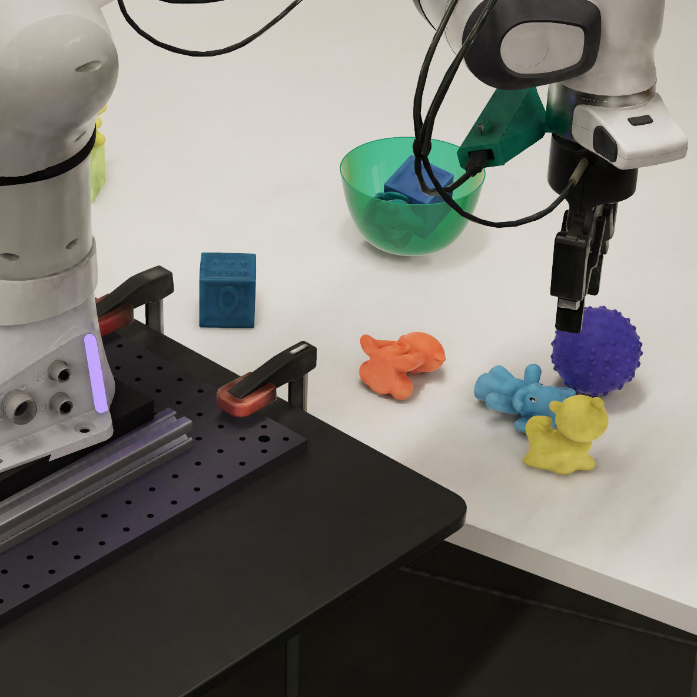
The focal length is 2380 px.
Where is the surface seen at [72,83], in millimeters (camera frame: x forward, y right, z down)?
(1661, -193, -185)

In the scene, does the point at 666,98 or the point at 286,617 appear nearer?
the point at 286,617

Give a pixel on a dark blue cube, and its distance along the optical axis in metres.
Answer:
[219, 285], 2.306 metres

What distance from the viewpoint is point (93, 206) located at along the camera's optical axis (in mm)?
2536

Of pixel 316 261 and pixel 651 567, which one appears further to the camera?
pixel 316 261

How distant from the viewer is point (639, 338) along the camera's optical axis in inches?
88.12

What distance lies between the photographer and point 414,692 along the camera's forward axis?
2.848 meters

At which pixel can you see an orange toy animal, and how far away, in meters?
(383, 375), 2.226 meters

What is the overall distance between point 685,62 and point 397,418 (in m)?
0.882

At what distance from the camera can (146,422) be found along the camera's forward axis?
6.325 ft

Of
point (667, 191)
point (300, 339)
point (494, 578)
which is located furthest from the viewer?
point (494, 578)

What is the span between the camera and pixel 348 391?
7.357 feet

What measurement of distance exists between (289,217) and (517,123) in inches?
24.19

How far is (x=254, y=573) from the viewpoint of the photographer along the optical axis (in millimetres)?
1827

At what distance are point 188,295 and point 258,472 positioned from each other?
487mm

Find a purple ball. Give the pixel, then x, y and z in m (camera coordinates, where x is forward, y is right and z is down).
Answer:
[587,354], at (2.197, 0.221, 0.006)

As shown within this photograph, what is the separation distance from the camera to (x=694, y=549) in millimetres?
2046

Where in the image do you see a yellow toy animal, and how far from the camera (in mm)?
[563, 452], 2123 mm

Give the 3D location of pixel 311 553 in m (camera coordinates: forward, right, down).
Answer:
(1.851, -0.029, 0.160)

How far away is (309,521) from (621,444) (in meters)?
0.411

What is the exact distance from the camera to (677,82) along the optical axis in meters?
2.843
